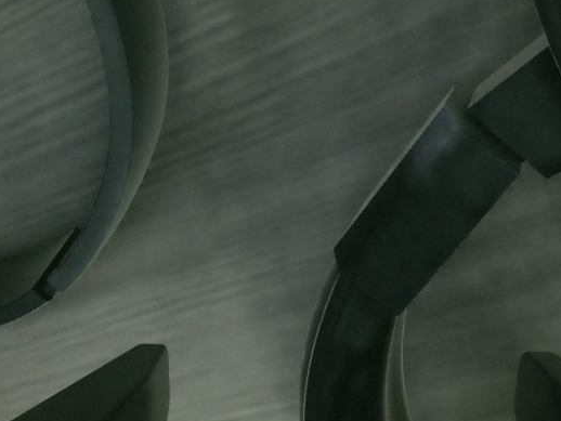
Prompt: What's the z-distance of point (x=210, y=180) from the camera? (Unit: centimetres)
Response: Maybe 15.9 centimetres.

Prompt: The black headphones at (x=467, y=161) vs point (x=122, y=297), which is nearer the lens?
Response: Looks like the black headphones at (x=467, y=161).

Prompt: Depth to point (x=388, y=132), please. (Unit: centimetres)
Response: 14.4 centimetres, roughly.

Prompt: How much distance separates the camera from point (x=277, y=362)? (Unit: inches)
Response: Estimated at 6.3 inches.

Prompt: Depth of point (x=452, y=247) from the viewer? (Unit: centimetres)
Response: Its depth is about 9.1 centimetres.

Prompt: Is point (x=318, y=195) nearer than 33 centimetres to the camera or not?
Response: Yes.

